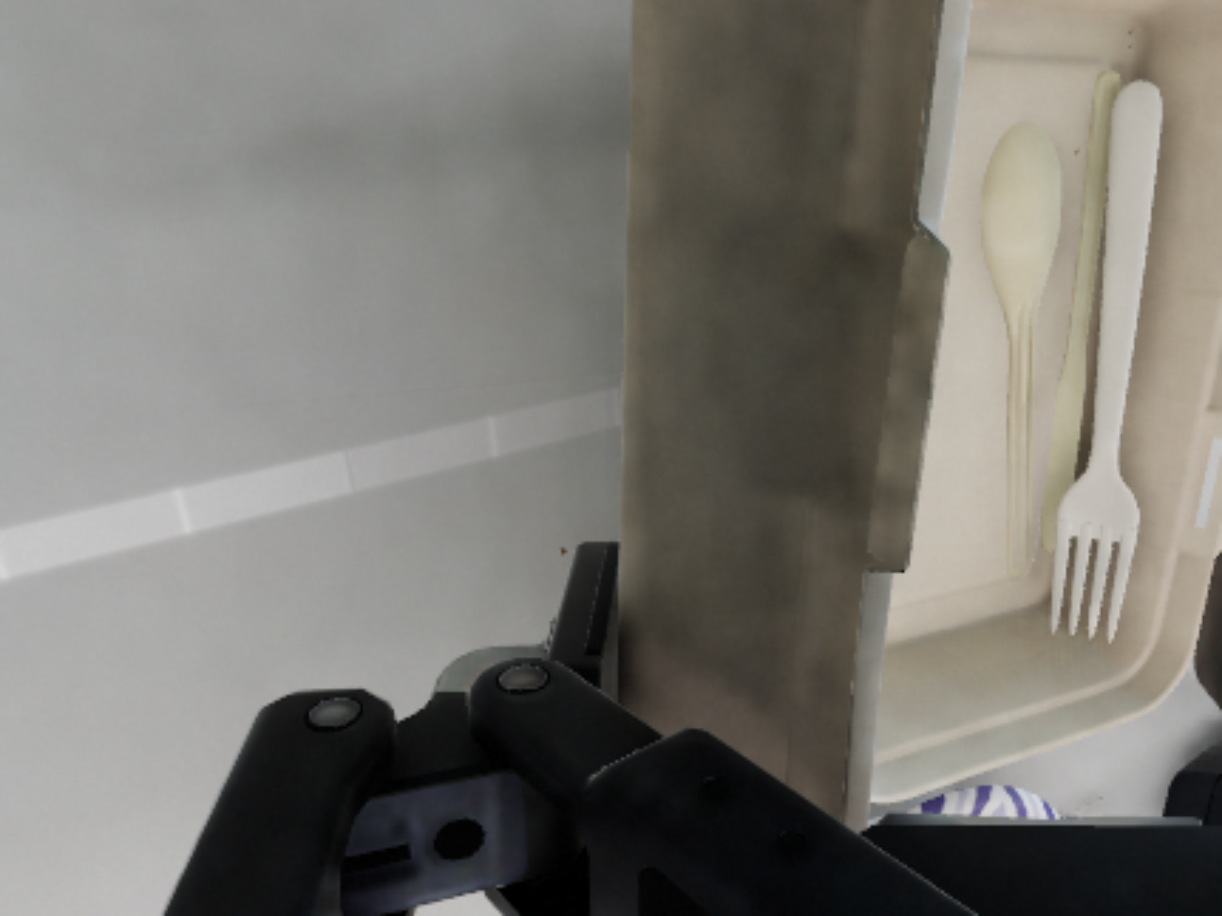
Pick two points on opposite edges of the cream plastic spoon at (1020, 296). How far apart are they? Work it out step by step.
True span ≈ 14.9 cm
Opposite edges: (1020, 122), (1020, 575)
Apparent span = 575 - 122 = 453 px
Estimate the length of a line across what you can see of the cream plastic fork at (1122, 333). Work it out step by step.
True span ≈ 13.9 cm
Opposite edges: (1095, 538), (1156, 88)
Apparent span = √((1156 - 1095)² + (538 - 88)²) = 454 px
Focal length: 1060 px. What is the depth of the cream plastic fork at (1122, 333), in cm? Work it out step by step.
Distance from the camera = focal length × true span / apparent span = 1060 × 13.9 / 454 = 32.5 cm
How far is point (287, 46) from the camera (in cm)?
20.8
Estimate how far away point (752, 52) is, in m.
0.102
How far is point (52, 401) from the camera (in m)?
0.206
